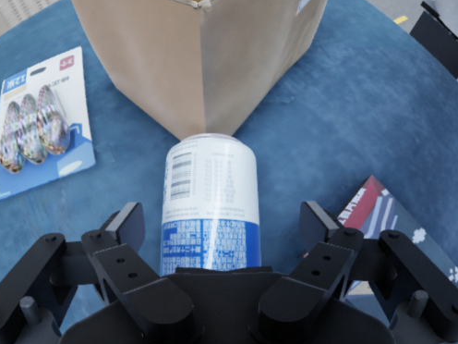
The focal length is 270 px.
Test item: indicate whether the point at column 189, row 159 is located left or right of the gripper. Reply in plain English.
The lateral correction needed for the point at column 189, row 159 is to the left.
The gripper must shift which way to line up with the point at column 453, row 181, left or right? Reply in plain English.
The point at column 453, row 181 is positioned to the gripper's right.
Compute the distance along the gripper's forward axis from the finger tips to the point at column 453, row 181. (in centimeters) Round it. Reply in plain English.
The gripper's remaining advance to be level with the point at column 453, row 181 is 8 centimeters.
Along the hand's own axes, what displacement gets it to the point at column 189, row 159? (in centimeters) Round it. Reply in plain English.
The fingertips will meet the point at column 189, row 159 after a gripper-frame move of 2 centimeters to the left, 3 centimeters up and 2 centimeters forward.
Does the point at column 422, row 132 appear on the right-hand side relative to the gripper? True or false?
True.
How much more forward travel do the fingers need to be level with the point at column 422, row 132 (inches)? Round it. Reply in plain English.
The axial distance from the jaws to the point at column 422, row 132 is 4 inches.
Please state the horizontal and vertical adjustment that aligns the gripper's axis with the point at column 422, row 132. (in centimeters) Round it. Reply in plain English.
In the tool frame, pointing the fingers straight at the point at column 422, row 132 calls for a shift of 23 centimeters to the right and 4 centimeters up.
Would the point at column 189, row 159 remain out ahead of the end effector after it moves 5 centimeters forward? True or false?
False.
